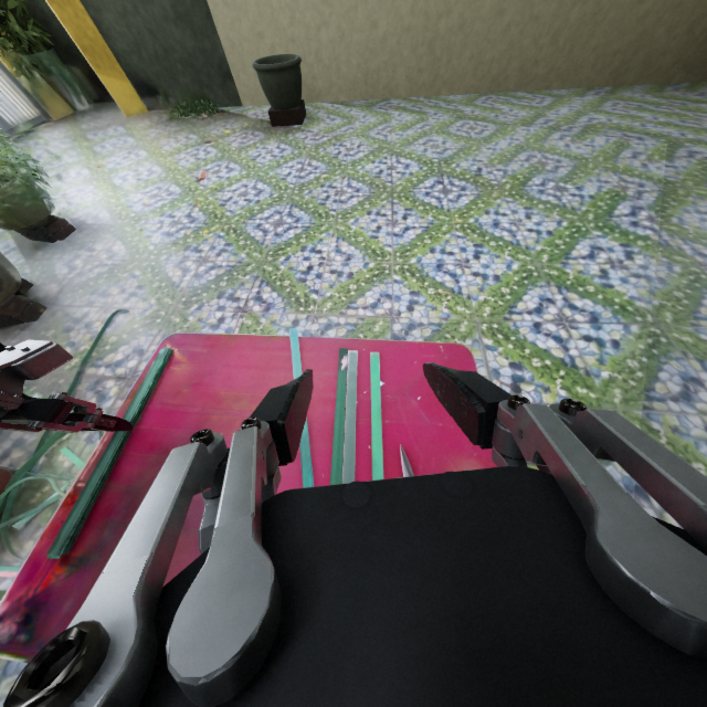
1. How much larger is the depth of pixel (x=347, y=381) than that of pixel (x=61, y=637)? Reply in plain English.
My estimate is 0.348 m.
2. Determine whether pixel (x=620, y=674) or the light green strip located at (x=378, y=445) is closer to the camera. Reply in plain English.
Pixel (x=620, y=674) is nearer the lens.
3. distance pixel (x=61, y=637) and the light green strip located at (x=378, y=445)
Reply in plain English.
It comes to 0.321 m.
4. quick q: pixel (x=380, y=440) farther from cam than pixel (x=676, y=351)?
no
5. Need depth of pixel (x=220, y=603) from the camera. Reply in plain English.
I'd say 0.024 m.
